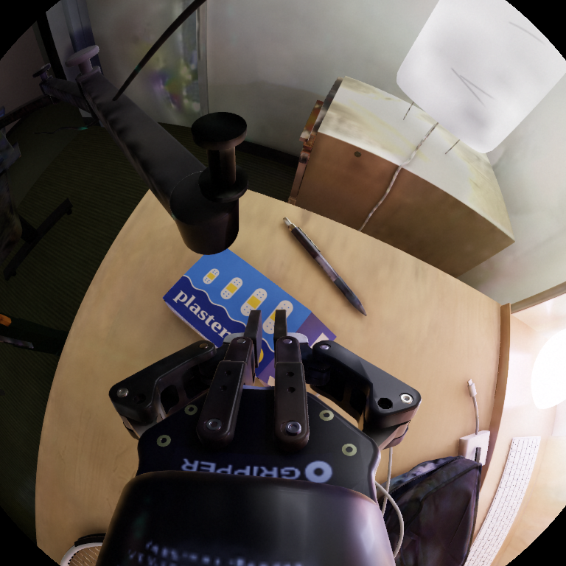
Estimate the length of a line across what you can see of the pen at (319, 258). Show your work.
Real size ~ 13.9 cm
Endpoints: (285, 217), (366, 314)
Size in the image = sqrt((366 - 285)**2 + (314 - 217)**2) = 126 px
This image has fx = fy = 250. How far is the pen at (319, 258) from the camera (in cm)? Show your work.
Depth = focal length * real size / size in the image = 250 * 13.9 / 126 = 27.6 cm
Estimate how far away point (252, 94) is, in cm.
95.0
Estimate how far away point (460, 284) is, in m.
0.294
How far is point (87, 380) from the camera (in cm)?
18.6
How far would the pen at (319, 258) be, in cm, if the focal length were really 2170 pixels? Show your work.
Depth = focal length * real size / size in the image = 2170 * 13.9 / 126 = 239.4 cm
